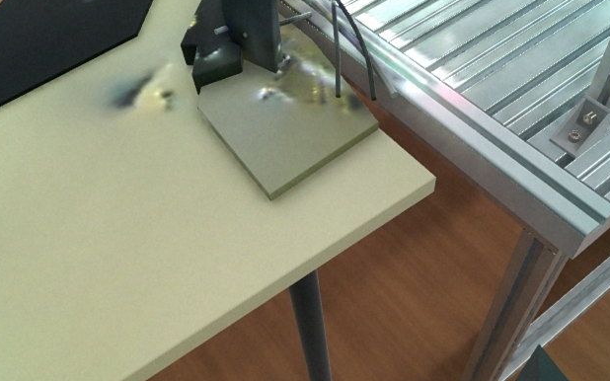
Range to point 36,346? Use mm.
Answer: 458 millimeters
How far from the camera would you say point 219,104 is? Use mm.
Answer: 589 millimeters
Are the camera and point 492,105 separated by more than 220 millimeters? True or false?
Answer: true
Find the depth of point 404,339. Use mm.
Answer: 1179 millimeters
